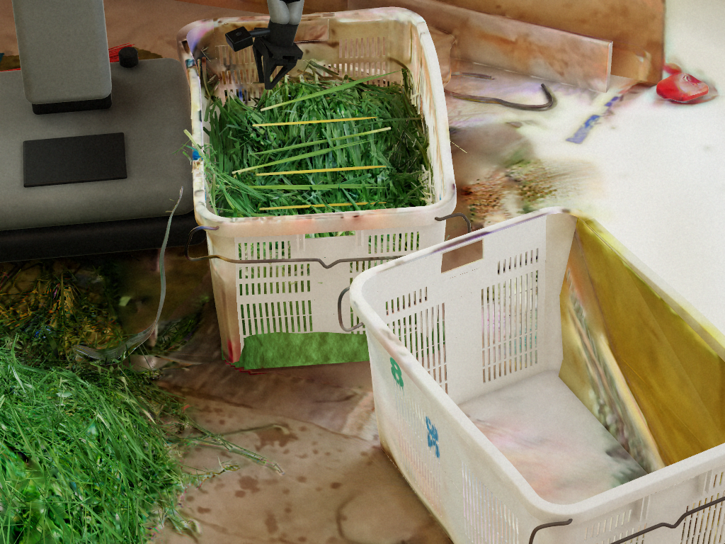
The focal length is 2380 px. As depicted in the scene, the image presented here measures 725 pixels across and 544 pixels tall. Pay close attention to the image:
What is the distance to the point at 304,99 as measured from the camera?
15.366 ft

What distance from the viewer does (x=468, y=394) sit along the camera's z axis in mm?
4349

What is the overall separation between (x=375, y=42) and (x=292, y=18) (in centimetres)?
24.6

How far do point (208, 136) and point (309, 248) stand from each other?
64.8cm

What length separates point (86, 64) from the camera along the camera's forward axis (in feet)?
15.037

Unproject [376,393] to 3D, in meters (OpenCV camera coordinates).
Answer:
(0.024, 0.213, 4.173)

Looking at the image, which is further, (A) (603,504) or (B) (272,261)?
(B) (272,261)

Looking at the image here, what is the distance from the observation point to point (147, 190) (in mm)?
4598

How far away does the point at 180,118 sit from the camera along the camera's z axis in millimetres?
4767

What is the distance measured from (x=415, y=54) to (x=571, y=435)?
89.7cm

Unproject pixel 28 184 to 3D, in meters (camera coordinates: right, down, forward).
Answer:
(-0.643, -0.168, 4.590)

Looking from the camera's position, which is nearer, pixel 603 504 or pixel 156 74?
pixel 603 504

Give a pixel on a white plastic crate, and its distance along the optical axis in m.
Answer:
[423,66], 4.652 m

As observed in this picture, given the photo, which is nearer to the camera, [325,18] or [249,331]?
[249,331]

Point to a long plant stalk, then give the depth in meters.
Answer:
(321, 93), 4.697 meters

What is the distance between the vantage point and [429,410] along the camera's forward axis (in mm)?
3957

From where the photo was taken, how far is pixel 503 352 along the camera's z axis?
14.223ft

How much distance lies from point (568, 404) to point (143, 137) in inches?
40.38

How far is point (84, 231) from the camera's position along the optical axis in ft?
15.188
